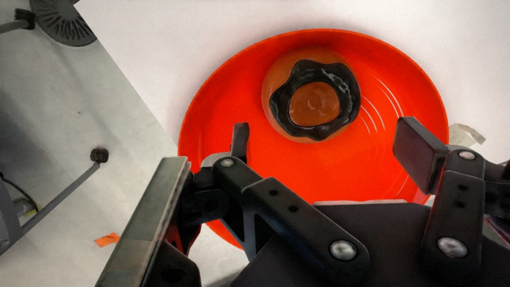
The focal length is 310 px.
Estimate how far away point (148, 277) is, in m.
0.072
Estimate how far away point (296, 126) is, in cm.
18.9
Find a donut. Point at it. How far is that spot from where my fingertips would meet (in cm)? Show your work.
Where the fingertips would meet: at (318, 129), depth ≈ 16.9 cm
Donut: at (317, 77), depth ≈ 17.6 cm
Ahead = object depth - fingertip depth = 17.6 - 16.9 = 0.7 cm
Right of the fingertips ≈ 0.1 cm
Down from the fingertips ≈ -2.9 cm
Total distance = √(ahead² + right² + down²) = √(0.7² + 0.1² + (-2.9)²) = 3.0 cm
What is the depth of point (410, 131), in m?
0.142
